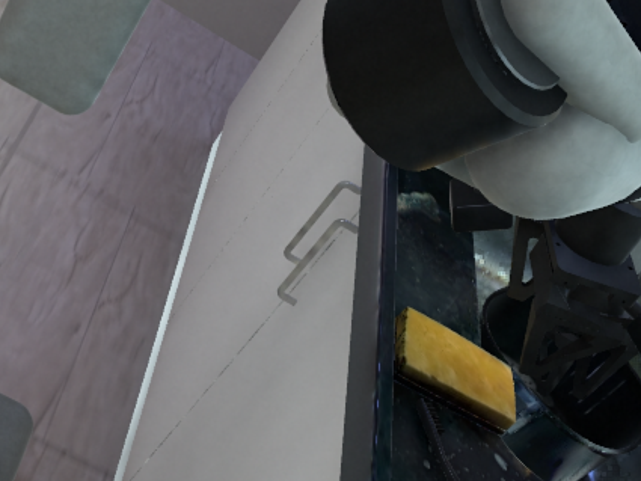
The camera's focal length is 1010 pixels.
Input: Can you tell how far the black cleaning brush near (x=421, y=406) is from the camera (inches)? Leave out the unit.
Output: 31.5
Input: Check: the yellow sponge near (x=472, y=389) nearer than 16 in to camera? Answer yes or no.
Output: no
Input: What distance is the spot at (x=11, y=52) from the camera at (inches)? Leave out the unit.
Output: 30.6
Input: The yellow sponge near (x=472, y=389) is how far from the black cleaning brush near (x=421, y=406) (inches)? Leave out the unit.
Output: 2.2
Input: Where along the depth axis is the spot at (x=465, y=134), counting from the camera (inches)? Leave out the unit.
Output: 16.0
Input: Which has the lower depth value, the spot at (x=190, y=330) or the spot at (x=386, y=24)?
Output: spot at (x=386, y=24)
Input: Quick one: depth of the spot at (x=483, y=91) (inches)? Leave out the unit.
Output: 15.2
Input: Does the spot at (x=397, y=131) or the spot at (x=332, y=150) sit farther from the camera?
Output: spot at (x=332, y=150)
